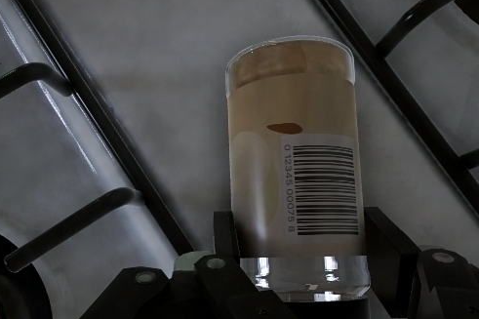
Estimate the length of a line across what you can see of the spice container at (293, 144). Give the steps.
Physical span ≈ 8.2 cm
Opposite edges: (285, 37), (305, 301)
Apparent span = √((305 − 285)² + (301 − 37)²) = 265 px
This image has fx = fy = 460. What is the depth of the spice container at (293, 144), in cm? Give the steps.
Distance from the camera = focal length × physical span ÷ apparent span = 460 × 8.2 ÷ 265 = 14.2 cm
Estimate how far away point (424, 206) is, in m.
0.18
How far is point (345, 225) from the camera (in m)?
0.14
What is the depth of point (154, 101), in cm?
19.2
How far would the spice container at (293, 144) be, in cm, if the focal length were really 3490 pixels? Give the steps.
Distance from the camera = focal length × physical span ÷ apparent span = 3490 × 8.2 ÷ 265 = 108.0 cm
